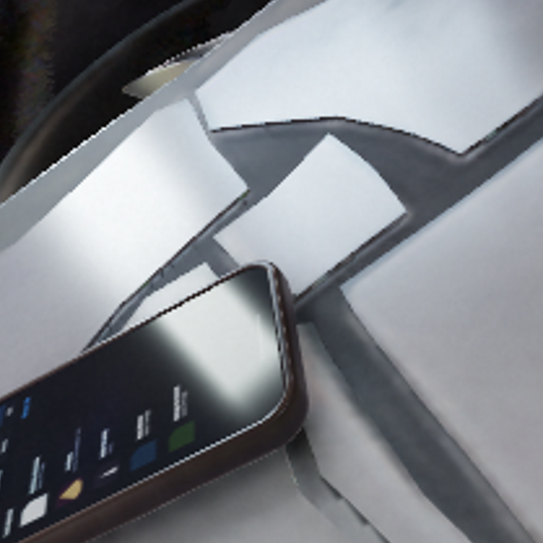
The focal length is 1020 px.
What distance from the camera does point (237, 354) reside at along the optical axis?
320 mm

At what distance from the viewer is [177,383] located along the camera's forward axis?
12.85 inches

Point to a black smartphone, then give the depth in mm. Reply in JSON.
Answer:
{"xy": [162, 385], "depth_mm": 330}

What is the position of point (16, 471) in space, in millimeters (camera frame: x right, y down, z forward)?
(-85, 67, 340)

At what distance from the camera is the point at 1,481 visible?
1.116ft

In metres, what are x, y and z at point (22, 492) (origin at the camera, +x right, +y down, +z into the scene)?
(-0.081, 0.072, 0.329)

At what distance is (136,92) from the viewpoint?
0.886 metres

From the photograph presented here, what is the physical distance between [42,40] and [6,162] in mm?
170

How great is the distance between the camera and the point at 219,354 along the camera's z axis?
1.068 ft

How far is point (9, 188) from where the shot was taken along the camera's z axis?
958mm

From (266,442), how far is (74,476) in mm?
70

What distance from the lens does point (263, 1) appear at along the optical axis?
0.977m

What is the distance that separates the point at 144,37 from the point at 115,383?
0.741 metres

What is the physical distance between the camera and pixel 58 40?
109.0cm
